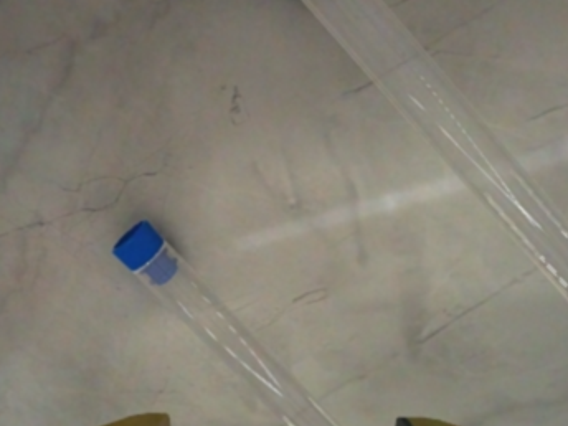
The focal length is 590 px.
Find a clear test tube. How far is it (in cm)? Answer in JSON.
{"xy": [195, 307], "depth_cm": 20.0}
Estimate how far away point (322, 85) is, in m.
0.171
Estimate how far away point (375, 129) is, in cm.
17.4
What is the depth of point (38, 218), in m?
0.213
